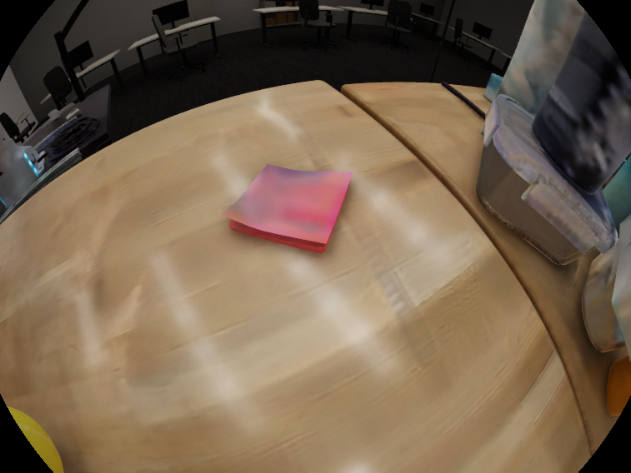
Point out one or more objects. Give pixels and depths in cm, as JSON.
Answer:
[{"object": "pink sticky notes", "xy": [293, 222], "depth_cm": 14.5}]

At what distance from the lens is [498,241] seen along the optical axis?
0.522 ft

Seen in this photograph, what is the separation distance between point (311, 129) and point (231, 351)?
19.3cm

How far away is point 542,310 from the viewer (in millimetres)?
127

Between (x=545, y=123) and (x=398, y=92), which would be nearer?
(x=545, y=123)

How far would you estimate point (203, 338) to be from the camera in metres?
0.113

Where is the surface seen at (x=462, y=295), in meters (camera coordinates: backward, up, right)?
(-0.133, -0.038, 0.094)

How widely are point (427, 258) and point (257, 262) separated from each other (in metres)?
0.106

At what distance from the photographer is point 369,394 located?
10.3cm

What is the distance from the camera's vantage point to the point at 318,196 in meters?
0.159

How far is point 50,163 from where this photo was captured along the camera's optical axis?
1.106 ft

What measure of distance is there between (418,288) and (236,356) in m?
0.110

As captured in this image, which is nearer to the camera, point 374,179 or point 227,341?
point 227,341

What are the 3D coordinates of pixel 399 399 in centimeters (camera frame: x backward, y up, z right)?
(-10.1, -8.4, 4.4)

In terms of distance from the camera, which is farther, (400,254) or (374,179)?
(374,179)

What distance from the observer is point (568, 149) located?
10.1 centimetres

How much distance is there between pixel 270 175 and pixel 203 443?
17.0cm

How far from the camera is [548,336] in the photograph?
0.376ft
